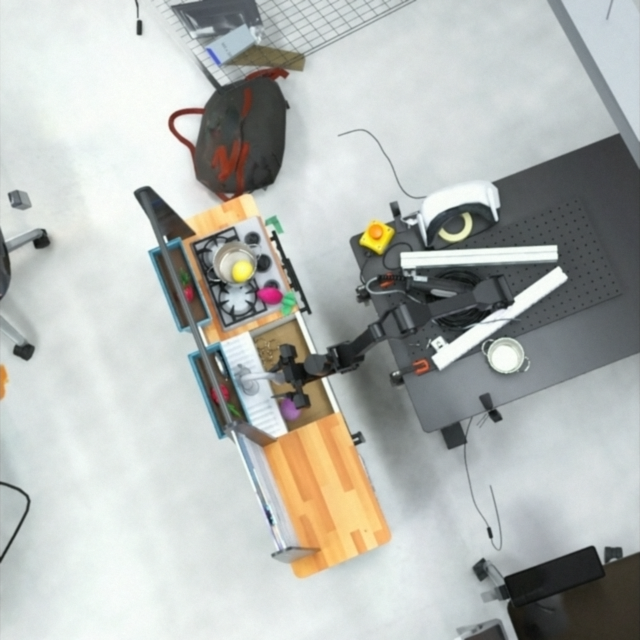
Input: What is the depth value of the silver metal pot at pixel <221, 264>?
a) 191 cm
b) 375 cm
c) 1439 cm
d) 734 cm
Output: b
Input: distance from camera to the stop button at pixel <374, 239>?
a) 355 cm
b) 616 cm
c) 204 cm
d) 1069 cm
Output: a
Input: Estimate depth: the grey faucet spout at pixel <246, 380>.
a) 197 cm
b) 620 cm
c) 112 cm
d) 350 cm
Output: d
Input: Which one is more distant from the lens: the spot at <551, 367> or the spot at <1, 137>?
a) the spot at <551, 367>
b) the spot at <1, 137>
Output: b
